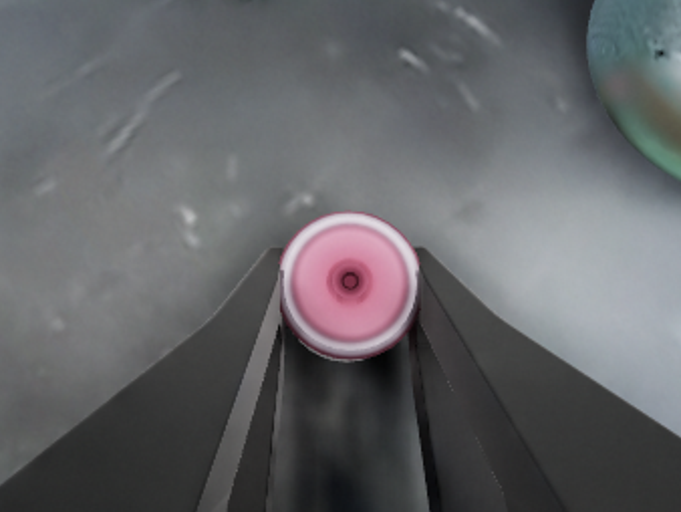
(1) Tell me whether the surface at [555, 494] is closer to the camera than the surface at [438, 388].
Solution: Yes
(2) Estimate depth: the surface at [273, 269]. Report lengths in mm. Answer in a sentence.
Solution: The camera is 107 millimeters from the surface at [273, 269].
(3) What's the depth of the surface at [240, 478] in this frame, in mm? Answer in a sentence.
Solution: Its depth is about 104 millimeters.
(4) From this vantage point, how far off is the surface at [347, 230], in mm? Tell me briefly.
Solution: About 110 millimeters from the camera.
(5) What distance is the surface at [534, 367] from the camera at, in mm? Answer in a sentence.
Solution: It's 77 millimeters away.
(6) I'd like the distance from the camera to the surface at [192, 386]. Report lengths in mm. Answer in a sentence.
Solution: The surface at [192, 386] sits about 72 millimeters away.
